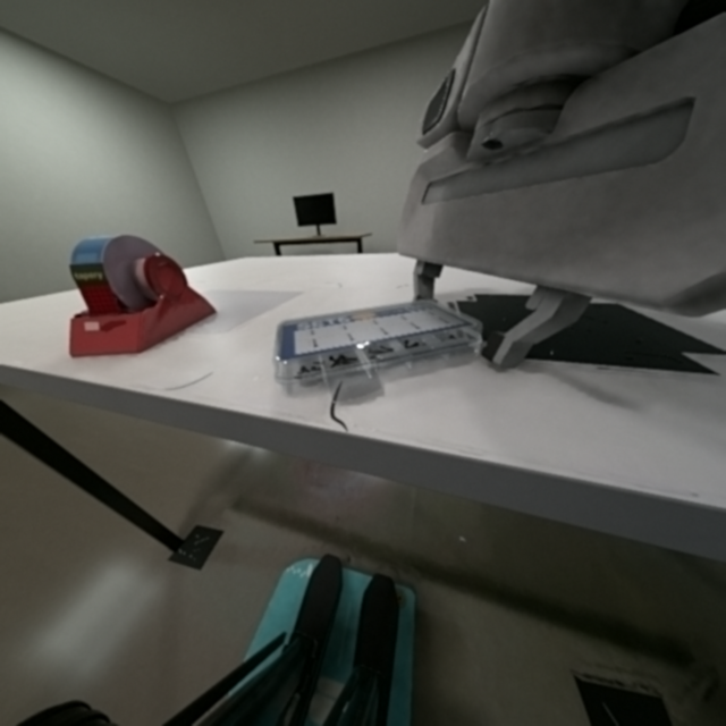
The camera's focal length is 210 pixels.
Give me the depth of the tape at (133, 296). Along the camera's viewing axis, the tape at (133, 296) is 18.4 centimetres out.
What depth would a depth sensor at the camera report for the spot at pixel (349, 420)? Relative to the camera, the spot at pixel (349, 420) sits at a depth of 10.1 centimetres.
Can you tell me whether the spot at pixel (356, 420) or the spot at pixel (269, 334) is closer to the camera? In the depth comparison of the spot at pixel (356, 420) and the spot at pixel (269, 334), the closer one is the spot at pixel (356, 420).
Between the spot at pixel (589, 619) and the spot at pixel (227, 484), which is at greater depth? Between the spot at pixel (227, 484) and the spot at pixel (589, 619), the one that lies farther from the camera is the spot at pixel (227, 484).
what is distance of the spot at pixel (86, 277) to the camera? The distance from the camera to the spot at pixel (86, 277) comes out to 16.5 centimetres.
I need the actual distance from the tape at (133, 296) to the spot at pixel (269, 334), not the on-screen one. From the tape at (133, 296) to the spot at pixel (269, 334) it is 11.8 centimetres.
